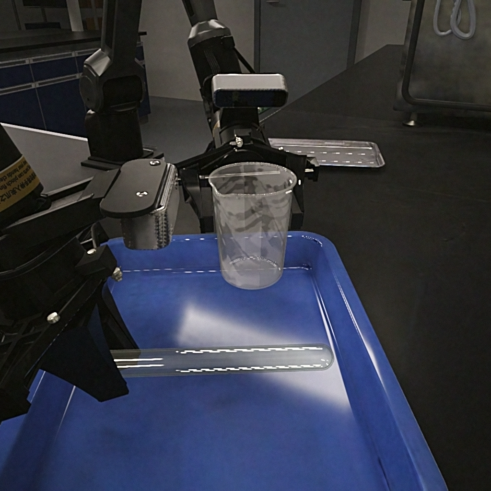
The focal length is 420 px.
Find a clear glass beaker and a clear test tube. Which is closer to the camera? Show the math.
Clear glass beaker: at (262, 187), depth ≈ 41.2 cm
Clear test tube: at (169, 361), depth ≈ 28.5 cm
Depths: 28.5 < 41.2
Closer: clear test tube
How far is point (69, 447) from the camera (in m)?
0.297
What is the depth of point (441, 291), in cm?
45.5
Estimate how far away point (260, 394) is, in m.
0.335
